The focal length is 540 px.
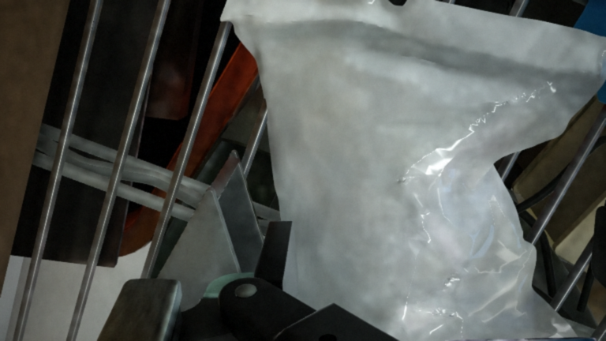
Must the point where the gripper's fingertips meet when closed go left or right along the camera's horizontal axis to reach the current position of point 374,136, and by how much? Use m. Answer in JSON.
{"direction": "left", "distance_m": 0.021}

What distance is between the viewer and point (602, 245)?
0.488ft

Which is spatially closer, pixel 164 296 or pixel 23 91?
pixel 164 296

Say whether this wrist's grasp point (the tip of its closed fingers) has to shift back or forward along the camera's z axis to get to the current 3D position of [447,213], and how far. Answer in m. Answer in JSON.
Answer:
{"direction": "back", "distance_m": 0.025}

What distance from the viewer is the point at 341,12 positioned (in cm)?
14.3

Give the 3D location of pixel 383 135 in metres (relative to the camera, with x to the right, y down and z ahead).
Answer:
(0.021, -0.009, 0.142)

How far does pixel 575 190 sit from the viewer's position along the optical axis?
0.420 m

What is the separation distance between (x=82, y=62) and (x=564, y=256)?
1.204 ft

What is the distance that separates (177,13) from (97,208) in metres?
0.119

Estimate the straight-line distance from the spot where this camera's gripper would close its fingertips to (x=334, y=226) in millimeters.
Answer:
34

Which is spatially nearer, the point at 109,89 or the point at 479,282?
the point at 479,282

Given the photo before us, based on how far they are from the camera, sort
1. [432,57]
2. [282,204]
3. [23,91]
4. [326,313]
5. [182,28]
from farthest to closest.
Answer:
[182,28] > [282,204] > [23,91] > [432,57] > [326,313]

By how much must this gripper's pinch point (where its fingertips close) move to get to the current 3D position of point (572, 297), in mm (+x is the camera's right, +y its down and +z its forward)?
(138, 69, 188)

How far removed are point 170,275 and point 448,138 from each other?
85 mm

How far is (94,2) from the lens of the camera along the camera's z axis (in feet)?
0.545

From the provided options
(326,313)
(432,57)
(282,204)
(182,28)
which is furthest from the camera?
(182,28)

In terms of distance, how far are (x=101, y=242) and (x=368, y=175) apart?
0.106 m

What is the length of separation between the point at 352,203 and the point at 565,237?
310 millimetres

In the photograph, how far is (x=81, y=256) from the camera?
0.910 ft

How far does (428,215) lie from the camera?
0.143m

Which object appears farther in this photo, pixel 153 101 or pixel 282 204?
pixel 153 101

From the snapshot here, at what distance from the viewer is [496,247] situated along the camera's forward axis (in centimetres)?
15.5

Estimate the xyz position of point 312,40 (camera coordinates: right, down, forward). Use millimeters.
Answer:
(3, -37, 153)

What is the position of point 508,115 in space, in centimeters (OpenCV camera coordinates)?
(5.0, -1.3, 13.2)

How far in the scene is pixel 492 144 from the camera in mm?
138

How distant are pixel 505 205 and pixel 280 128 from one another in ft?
0.230

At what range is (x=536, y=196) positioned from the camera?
265 millimetres
